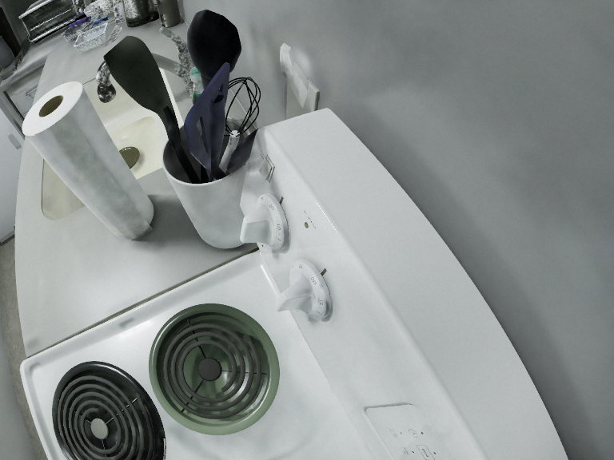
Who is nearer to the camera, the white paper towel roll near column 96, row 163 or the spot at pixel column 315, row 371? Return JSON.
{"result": "white paper towel roll near column 96, row 163"}
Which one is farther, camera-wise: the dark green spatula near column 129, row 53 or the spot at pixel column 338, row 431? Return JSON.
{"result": "spot at pixel column 338, row 431"}
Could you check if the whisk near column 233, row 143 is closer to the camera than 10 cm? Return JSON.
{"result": false}
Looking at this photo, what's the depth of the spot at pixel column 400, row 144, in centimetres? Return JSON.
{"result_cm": 23.4}
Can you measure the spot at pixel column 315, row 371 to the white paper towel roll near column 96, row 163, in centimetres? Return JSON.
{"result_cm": 42.4}
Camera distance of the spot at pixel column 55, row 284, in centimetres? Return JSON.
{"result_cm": 42.2}
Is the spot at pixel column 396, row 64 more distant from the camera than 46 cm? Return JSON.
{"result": false}
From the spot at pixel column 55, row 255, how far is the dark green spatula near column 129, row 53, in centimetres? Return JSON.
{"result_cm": 42.3}
